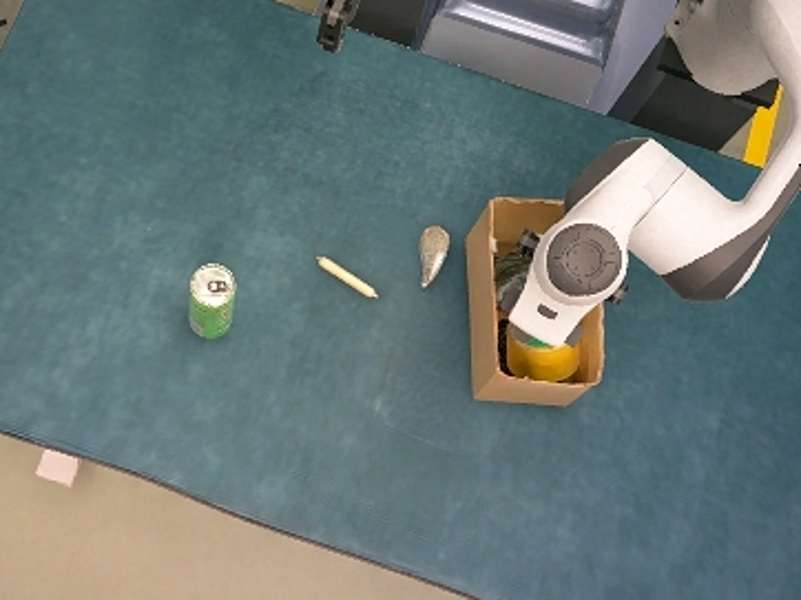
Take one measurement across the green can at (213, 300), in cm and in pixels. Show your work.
Real span ≈ 5.4 cm
Edges: (190, 299), (234, 302)
Span in the image = √((234 − 190)² + (302 − 299)²) = 44 px
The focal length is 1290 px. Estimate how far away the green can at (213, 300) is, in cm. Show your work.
Depth = focal length × real span ÷ span in the image = 1290 × 5.4 ÷ 44 = 158.3 cm
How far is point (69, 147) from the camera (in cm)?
178.9
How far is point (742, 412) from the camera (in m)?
1.715
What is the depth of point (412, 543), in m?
1.648
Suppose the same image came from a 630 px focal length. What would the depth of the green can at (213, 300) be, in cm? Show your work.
Depth = focal length × real span ÷ span in the image = 630 × 5.4 ÷ 44 = 77.3 cm
